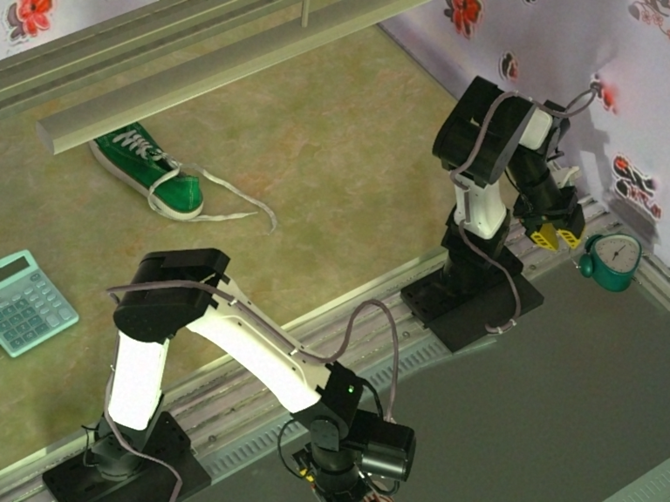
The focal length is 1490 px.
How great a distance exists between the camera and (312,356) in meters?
1.74

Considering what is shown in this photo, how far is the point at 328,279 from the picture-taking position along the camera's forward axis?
7.564 ft

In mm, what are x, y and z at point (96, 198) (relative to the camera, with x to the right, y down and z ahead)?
(-379, -84, 2370)

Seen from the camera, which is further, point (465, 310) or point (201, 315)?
point (465, 310)

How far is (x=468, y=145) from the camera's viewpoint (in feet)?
6.42

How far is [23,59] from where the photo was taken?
1.10 meters

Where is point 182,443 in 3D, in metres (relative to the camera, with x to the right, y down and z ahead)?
(-0.209, 0.264, 2.053)

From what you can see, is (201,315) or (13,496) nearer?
(201,315)

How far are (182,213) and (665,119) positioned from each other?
755 millimetres

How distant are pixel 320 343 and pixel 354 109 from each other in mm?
506

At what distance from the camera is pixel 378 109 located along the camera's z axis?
2567mm

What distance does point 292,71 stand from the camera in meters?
2.61

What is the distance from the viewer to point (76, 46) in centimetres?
113.0

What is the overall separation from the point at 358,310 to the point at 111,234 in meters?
0.62

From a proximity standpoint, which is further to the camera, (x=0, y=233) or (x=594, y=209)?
(x=594, y=209)

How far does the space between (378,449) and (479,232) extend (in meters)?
0.48

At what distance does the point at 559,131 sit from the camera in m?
2.21
